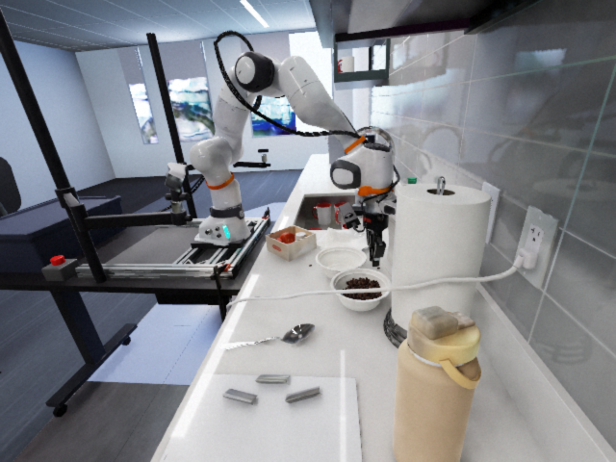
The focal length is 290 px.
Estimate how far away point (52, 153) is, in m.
0.853
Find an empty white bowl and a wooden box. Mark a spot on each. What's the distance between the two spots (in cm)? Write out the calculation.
Empty white bowl: pixel (339, 261), depth ≈ 95.0 cm
Wooden box: pixel (285, 254), depth ≈ 99.3 cm
Gap in the image plane ≈ 18.1 cm
Depth gap = 99.3 - 95.0 = 4.3 cm
Total distance = √(gap in the image plane² + depth gap²) = √(18.1² + 4.3²) = 18.6 cm
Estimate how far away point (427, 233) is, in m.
0.502
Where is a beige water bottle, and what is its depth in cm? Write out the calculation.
Location: (427, 396)
Edge pixels: (394, 399), (471, 404)
Size in pixels = √((471 - 394)² + (404 - 399)²) = 77 px
True size ≈ 9.2 cm
Distance = focal length · true size / size in pixels = 290 · 9.2 / 77 = 34.6 cm
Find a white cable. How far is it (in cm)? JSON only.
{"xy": [529, 259], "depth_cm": 44.2}
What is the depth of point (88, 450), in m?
1.293
